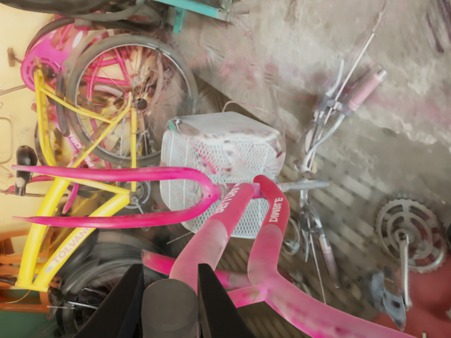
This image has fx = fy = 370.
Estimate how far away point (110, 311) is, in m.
0.08
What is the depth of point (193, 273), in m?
0.34
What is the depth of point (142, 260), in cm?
124.1
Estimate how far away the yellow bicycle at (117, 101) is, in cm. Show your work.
Real size ≈ 53.4 cm
Opposite edges: (112, 36), (122, 166)
Size in the image = √((122 − 112)² + (166 − 36)²) = 130 px
Distance = focal length × real size ÷ size in the image = 370 × 53.4 ÷ 130 = 152.0 cm
